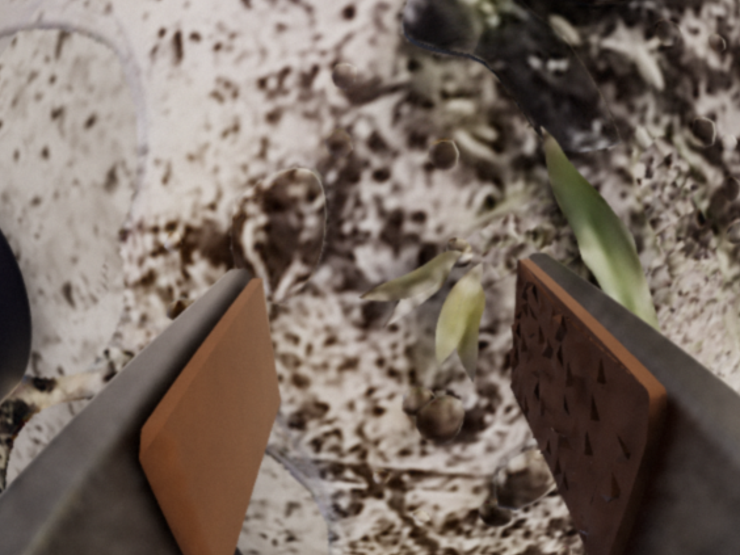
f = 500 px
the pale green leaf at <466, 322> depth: 5.1 inches
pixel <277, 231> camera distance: 5.0 inches
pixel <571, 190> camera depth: 4.8 inches
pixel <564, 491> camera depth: 2.3 inches
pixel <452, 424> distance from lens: 5.4 inches
